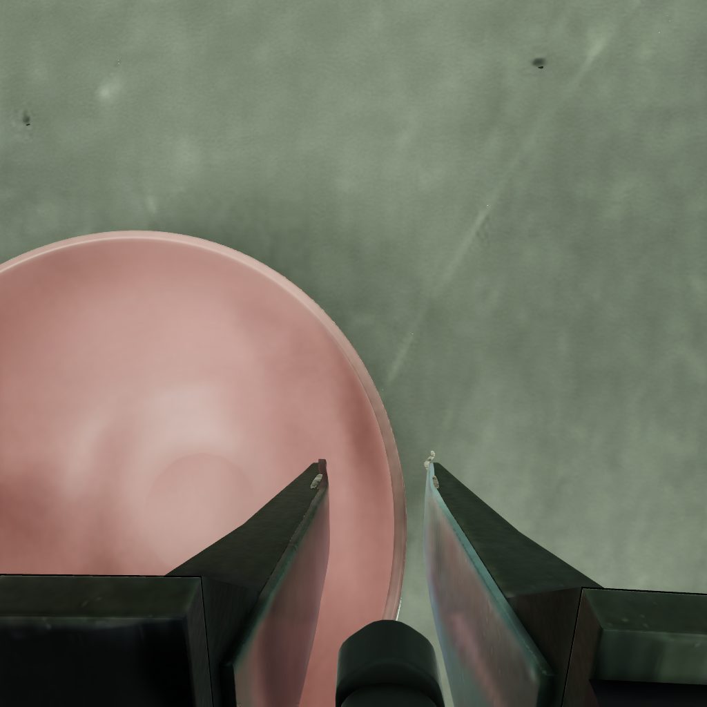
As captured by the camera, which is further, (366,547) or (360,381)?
(366,547)

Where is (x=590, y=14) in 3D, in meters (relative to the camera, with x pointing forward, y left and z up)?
(0.236, -0.097, 0.139)

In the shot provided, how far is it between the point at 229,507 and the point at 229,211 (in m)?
0.116

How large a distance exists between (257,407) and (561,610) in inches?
5.94

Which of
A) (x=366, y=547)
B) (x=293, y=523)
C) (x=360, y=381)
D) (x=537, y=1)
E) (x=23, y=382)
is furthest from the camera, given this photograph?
(x=537, y=1)

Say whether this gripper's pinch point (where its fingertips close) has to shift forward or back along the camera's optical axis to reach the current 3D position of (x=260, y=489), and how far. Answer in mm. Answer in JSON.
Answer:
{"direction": "forward", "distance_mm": 66}

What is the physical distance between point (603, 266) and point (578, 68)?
84mm

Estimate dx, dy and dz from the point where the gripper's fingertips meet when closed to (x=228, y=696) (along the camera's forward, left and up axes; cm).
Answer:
(-6.9, 1.9, -0.8)

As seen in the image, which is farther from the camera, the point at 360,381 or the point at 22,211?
the point at 22,211

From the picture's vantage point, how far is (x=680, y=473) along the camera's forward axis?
19.0 centimetres

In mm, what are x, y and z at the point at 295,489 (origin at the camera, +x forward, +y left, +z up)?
(112, 11, -26)

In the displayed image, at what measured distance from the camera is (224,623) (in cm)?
6.3

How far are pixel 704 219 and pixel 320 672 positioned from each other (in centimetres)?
19.9

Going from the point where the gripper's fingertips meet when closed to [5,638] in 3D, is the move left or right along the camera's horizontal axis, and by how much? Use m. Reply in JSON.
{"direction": "left", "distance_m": 0.037}

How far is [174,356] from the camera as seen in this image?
0.198 m

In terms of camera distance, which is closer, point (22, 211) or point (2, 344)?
point (2, 344)

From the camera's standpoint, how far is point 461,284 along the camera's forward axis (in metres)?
0.214

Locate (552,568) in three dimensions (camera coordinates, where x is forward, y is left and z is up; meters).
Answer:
(0.083, -0.029, -0.031)

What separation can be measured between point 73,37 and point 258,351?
0.623 feet

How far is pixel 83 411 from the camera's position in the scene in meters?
0.199

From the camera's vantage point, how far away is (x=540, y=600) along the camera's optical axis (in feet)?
0.213

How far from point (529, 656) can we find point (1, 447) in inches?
7.03

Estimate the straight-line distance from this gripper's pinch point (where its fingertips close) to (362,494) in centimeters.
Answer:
3.8

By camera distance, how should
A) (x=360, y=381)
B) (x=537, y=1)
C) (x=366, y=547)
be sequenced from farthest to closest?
(x=537, y=1) → (x=366, y=547) → (x=360, y=381)

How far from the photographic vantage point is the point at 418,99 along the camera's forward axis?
0.235 metres

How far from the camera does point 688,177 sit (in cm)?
21.4

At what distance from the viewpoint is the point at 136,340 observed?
0.631 feet
